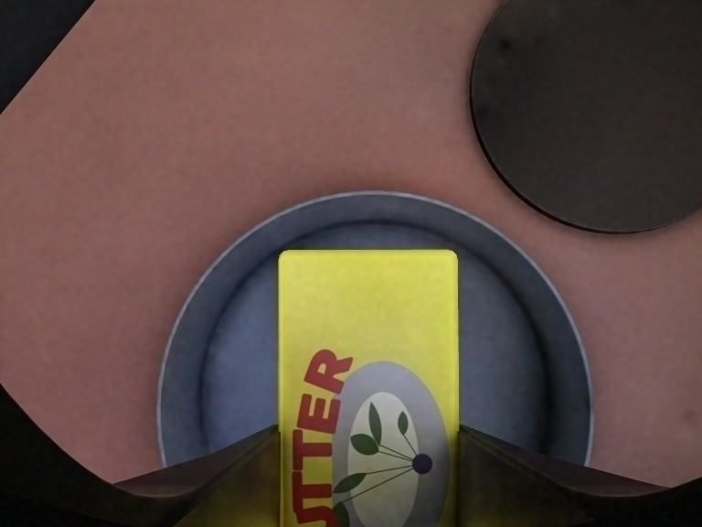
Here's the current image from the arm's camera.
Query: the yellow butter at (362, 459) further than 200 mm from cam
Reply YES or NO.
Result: NO
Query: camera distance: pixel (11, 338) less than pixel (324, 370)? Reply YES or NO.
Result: NO
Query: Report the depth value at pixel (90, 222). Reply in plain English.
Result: Depth: 221 mm.
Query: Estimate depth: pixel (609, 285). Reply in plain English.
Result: The camera is 214 mm from pixel (609, 285).
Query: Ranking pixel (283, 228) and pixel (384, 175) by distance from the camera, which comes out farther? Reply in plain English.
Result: Farther: pixel (384, 175)
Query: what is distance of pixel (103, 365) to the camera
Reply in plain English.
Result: Pixel (103, 365) sits about 216 mm away.
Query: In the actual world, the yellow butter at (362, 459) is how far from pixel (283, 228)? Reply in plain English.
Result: 87 mm or so.
